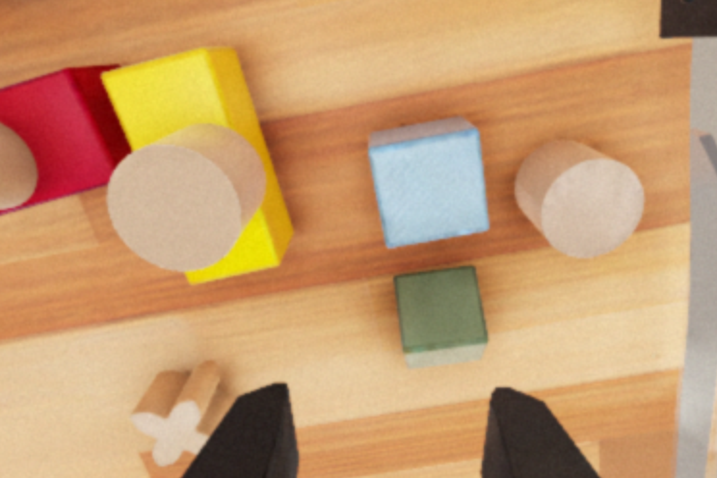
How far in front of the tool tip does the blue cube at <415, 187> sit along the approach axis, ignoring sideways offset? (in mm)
49 millimeters
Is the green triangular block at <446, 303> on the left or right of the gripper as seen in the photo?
right
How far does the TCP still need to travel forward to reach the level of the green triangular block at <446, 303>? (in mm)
64 millimeters
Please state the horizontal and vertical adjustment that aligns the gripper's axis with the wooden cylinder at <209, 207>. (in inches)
left by 1.5 inches, up by 1.8 inches
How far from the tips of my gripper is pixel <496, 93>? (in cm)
10.5 centimeters
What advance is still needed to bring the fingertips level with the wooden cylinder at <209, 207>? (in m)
0.018 meters
